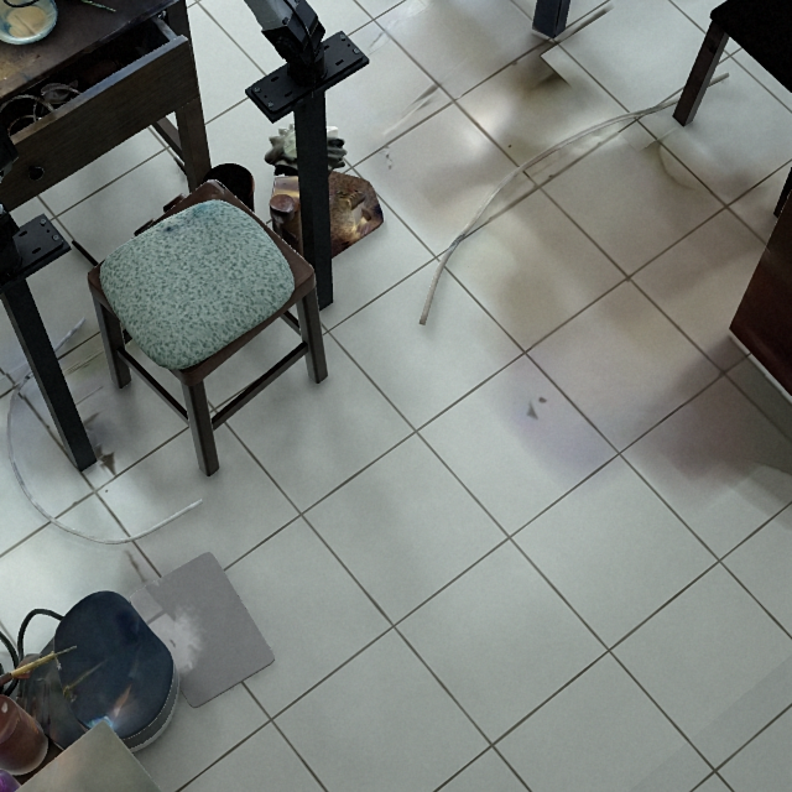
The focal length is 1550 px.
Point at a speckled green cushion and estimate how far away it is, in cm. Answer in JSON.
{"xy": [170, 279], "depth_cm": 287.1}
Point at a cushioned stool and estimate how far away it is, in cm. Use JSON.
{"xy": [213, 189], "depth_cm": 301.9}
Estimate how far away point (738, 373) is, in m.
3.371
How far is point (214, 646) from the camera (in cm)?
307.7
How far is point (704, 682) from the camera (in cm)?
307.3
